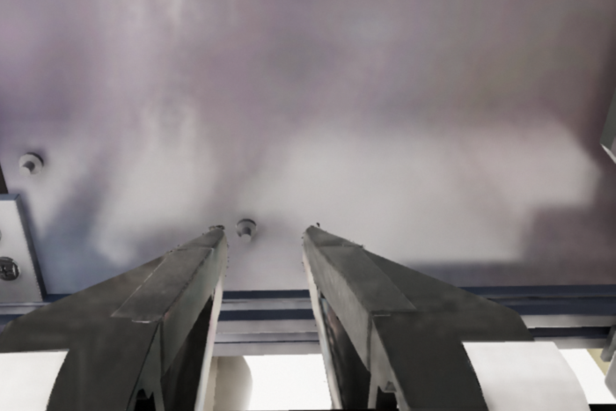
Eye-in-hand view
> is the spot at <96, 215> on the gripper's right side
No
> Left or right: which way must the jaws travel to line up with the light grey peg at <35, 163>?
Left
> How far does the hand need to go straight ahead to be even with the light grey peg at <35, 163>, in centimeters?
5.3 cm
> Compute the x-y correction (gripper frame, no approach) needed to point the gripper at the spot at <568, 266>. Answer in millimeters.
Right 130 mm; down 48 mm
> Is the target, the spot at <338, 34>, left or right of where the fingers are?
Right
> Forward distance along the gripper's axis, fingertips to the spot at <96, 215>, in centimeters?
5.7 cm
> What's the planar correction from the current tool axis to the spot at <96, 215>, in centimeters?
Left 6.7 cm; down 1.9 cm
